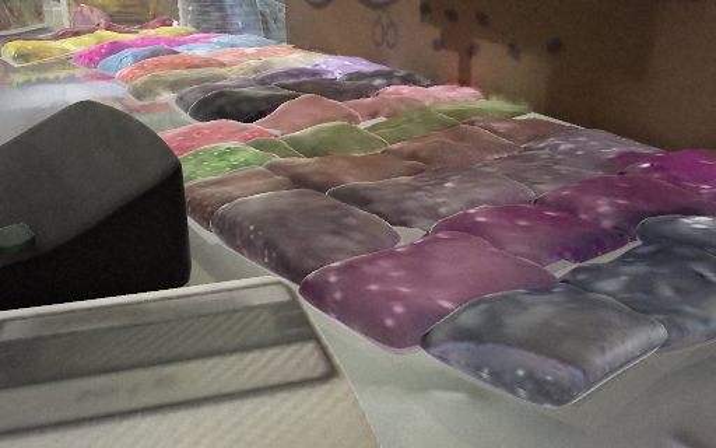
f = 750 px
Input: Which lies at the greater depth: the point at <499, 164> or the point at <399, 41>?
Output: The point at <399, 41> is more distant.
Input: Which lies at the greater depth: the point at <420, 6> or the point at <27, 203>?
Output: The point at <420, 6> is more distant.
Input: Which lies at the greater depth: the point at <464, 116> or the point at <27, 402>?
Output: The point at <464, 116> is more distant.
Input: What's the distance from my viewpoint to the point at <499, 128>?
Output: The point at <499, 128> sits about 33.6 centimetres away.
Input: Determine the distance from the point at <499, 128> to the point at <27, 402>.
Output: 25.0 centimetres
